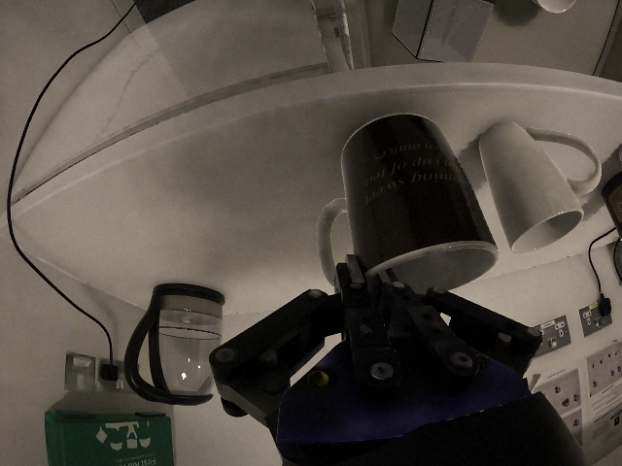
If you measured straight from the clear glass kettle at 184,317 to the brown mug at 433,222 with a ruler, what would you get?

18.9 in

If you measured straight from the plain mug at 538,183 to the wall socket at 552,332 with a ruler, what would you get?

26.4 in

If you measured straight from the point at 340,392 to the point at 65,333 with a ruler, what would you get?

25.3 in

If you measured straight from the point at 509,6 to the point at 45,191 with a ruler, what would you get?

26.6 in

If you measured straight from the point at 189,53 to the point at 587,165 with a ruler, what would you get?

22.2 in

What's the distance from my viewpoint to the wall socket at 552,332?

19.9 in

